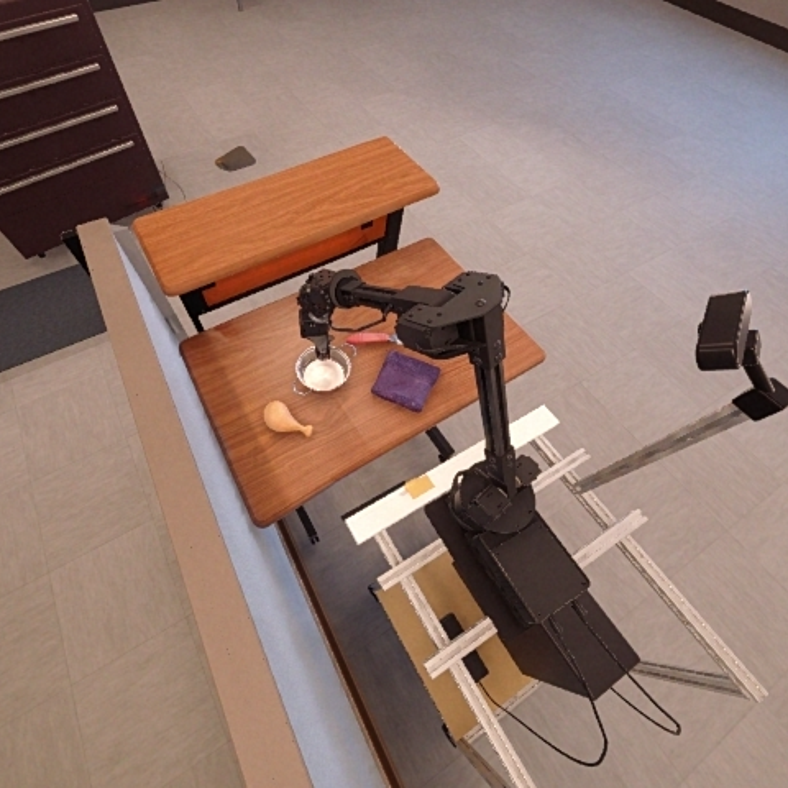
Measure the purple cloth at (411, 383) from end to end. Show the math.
True size ≈ 9.8 cm
Opposite edges: (381, 369), (429, 392)
Size in the image = √((429 - 381)² + (392 - 369)²) = 53 px
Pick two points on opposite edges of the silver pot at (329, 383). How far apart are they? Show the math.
True size ≈ 10.0 cm
Opposite edges: (295, 369), (349, 369)
Size in the image = 349 - 295 = 54 px
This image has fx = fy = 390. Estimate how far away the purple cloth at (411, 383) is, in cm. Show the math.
Depth = focal length · true size / size in the image = 390 · 9.8 / 53 = 72.1 cm
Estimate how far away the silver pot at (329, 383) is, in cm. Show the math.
Depth = focal length · true size / size in the image = 390 · 10.0 / 54 = 72.2 cm
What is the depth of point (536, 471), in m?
0.486
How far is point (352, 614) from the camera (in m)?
1.076
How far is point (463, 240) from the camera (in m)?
1.805
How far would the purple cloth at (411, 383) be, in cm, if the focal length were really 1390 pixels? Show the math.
Depth = focal length · true size / size in the image = 1390 · 9.8 / 53 = 257.0 cm
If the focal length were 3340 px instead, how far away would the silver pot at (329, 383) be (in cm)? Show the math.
Depth = focal length · true size / size in the image = 3340 · 10.0 / 54 = 618.5 cm
